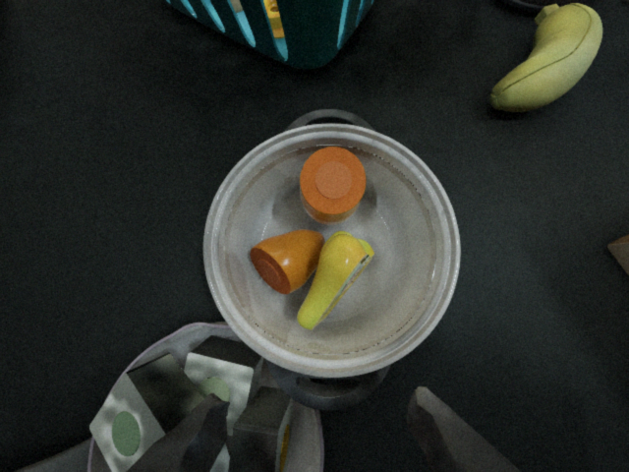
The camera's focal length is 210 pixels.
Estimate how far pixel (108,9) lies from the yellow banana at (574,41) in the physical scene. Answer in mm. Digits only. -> 382
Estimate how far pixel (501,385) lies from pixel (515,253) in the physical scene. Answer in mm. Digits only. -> 87
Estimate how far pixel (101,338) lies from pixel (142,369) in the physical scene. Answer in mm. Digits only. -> 76
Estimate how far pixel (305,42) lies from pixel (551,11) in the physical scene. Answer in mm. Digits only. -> 188
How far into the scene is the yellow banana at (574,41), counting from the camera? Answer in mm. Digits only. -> 136
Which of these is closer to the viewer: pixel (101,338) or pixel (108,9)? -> pixel (101,338)
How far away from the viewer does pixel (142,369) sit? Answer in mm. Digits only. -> 102
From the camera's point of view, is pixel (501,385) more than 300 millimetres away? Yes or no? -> no
